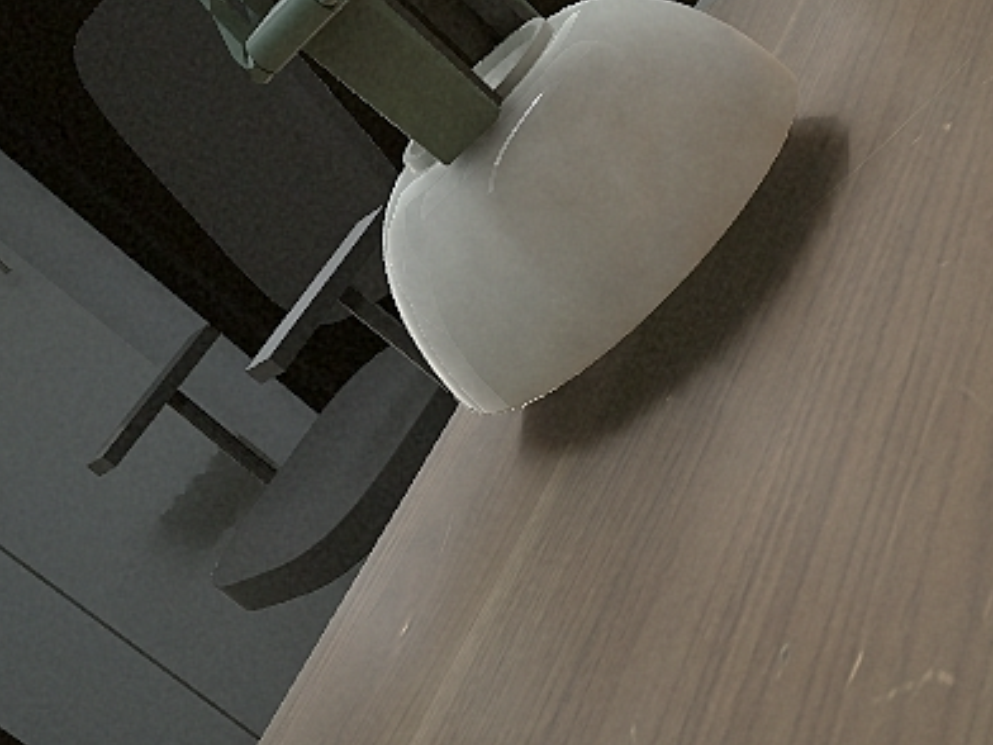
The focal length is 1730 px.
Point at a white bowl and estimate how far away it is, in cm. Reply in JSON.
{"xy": [647, 178], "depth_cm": 46.2}
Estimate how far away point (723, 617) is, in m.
0.360
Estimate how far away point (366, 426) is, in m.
2.386
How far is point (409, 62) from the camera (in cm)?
46.1
